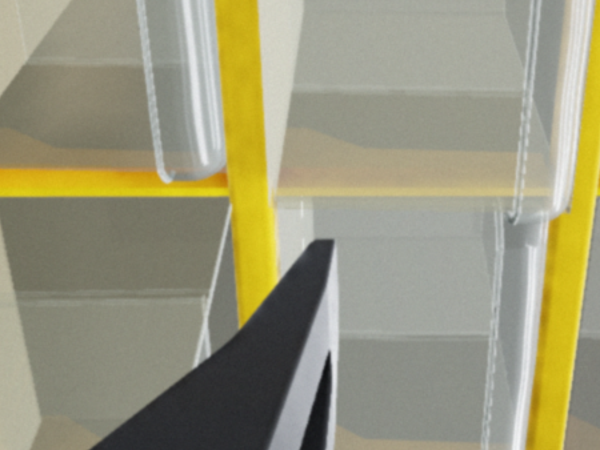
Prompt: Say the depth of pixel (106, 185). Measure in centimetres. Tell me briefly.
Response: Estimated at 28.6 centimeters.

Prompt: Estimate the distance that separates pixel (256, 172) and pixel (179, 434). Measure in centimetres. Tell me briefly.
Response: Approximately 19.9 centimeters.

Prompt: Tell me the distance from the viewpoint to pixel (88, 188). Measure in centimetres. Answer in a sentence.
Response: That's 28.6 centimeters.

Prompt: Pixel (234, 392) is how far from the camera? Measure in centimetres. Tell me briefly.
Response: Roughly 8.8 centimeters.

Prompt: how far away is pixel (247, 116) from the camera in this shot
Measure in centimetres. Tell me briefly.
Response: About 26.8 centimeters.

Prompt: whether pixel (256, 172) is farther from the viewer than pixel (179, 434)
(yes/no)
Response: yes

